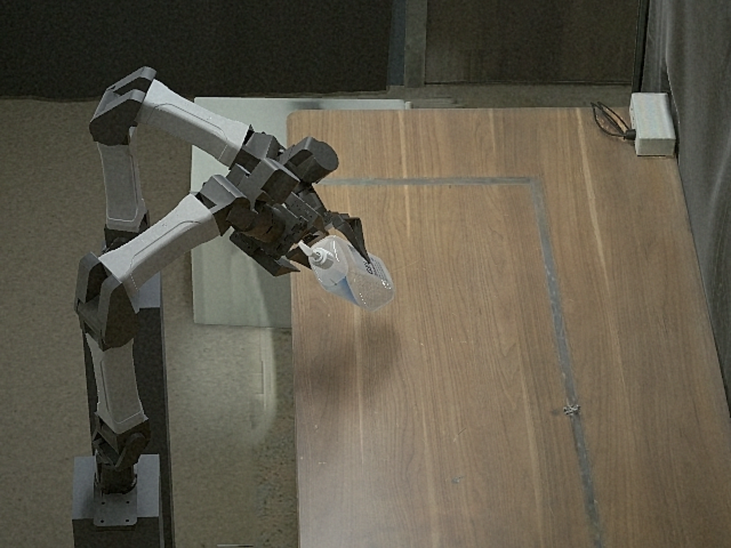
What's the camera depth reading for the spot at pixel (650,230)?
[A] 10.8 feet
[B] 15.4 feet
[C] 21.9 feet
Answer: [B]
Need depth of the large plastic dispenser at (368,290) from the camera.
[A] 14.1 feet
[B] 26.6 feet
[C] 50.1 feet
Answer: [A]
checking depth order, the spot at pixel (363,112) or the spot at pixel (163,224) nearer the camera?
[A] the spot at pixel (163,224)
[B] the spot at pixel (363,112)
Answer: [A]
